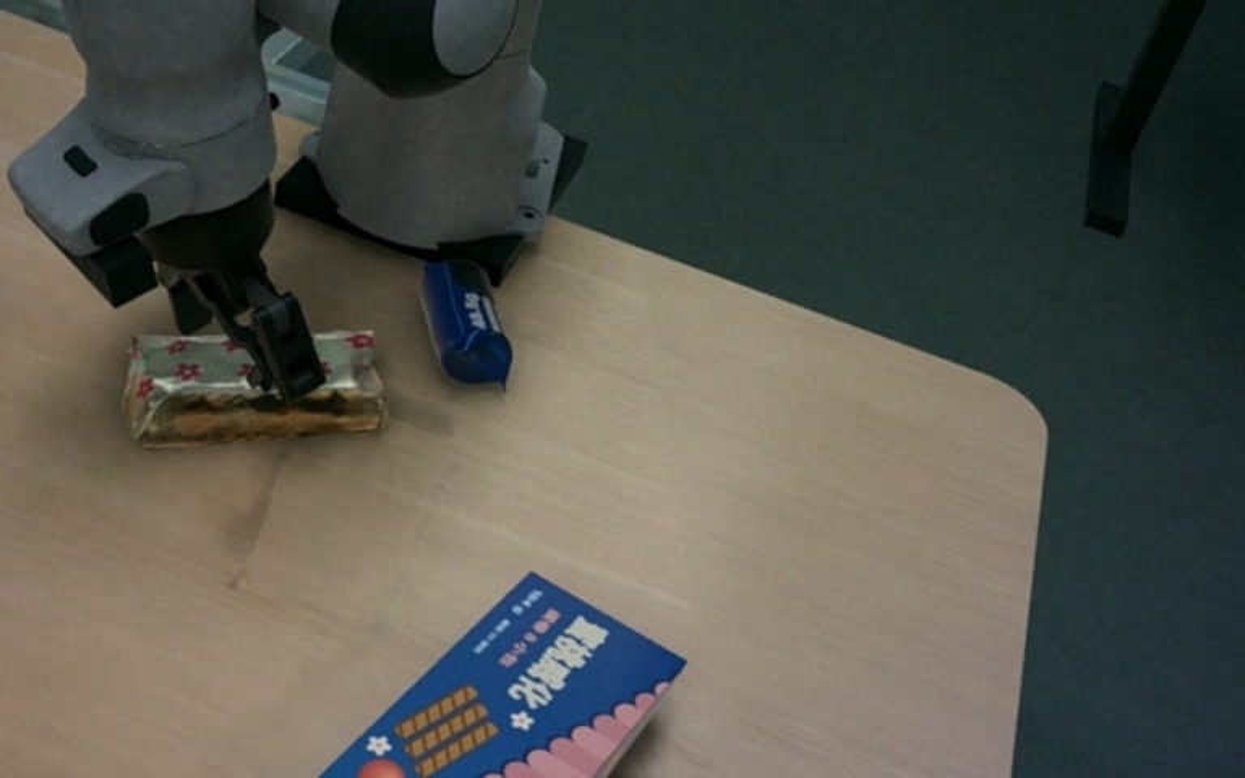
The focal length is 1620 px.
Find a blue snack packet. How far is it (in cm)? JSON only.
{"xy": [453, 310], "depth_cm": 102.9}
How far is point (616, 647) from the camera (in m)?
0.824
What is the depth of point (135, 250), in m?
0.803
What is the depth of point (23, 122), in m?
1.150
